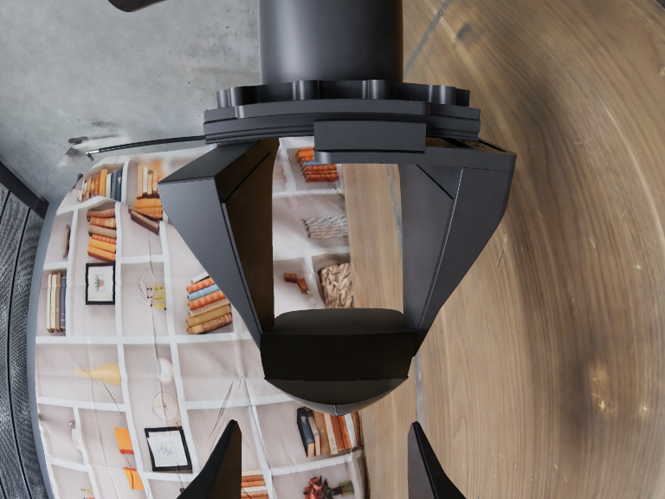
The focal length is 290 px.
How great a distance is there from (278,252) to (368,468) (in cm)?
58.0

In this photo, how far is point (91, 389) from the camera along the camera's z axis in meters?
0.448

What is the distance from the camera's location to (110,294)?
1.800 feet

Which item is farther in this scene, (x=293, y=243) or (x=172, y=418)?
(x=293, y=243)

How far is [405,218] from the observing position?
12.5cm

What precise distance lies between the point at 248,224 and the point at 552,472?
1.046ft

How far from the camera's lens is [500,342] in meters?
0.253

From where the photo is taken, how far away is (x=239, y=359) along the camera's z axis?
1.903 feet

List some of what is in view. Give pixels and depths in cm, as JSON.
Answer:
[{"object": "black computer mouse", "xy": [370, 363], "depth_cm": 9.0}]

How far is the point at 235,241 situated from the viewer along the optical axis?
8.3 cm

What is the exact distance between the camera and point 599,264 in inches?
6.02

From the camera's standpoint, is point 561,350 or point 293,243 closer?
point 561,350

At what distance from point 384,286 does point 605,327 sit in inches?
15.96

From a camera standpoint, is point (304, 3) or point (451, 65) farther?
point (451, 65)

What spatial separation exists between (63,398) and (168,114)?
0.883 metres

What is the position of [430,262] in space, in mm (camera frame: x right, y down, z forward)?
(33, 4, 92)

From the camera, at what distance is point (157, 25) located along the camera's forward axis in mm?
450

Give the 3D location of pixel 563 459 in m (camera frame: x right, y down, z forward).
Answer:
(0.204, 0.186, 0.144)
